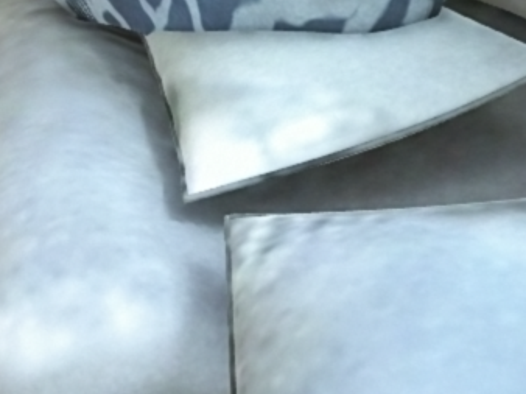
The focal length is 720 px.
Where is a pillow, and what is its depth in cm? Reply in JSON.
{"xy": [318, 117], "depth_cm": 60.9}
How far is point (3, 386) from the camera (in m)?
0.530
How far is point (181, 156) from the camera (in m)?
0.651
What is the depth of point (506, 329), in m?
0.372
